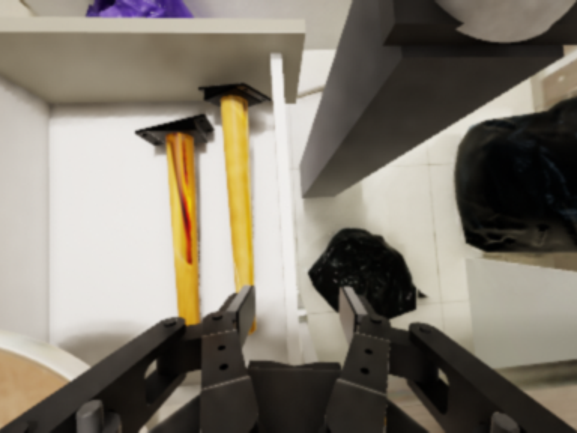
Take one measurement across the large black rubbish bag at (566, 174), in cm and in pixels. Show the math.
Real span ≈ 49.3 cm
Edge pixels: (566, 99), (566, 252)
Span in pixels = 252 - 99 = 153 px
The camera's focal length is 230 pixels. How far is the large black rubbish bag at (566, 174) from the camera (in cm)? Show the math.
Depth = focal length × real span / span in pixels = 230 × 49.3 / 153 = 74.1 cm
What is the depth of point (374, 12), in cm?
21.9
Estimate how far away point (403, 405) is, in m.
0.161
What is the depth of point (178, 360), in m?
0.094
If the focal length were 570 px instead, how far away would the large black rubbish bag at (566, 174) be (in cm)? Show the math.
Depth = focal length × real span / span in pixels = 570 × 49.3 / 153 = 183.7 cm
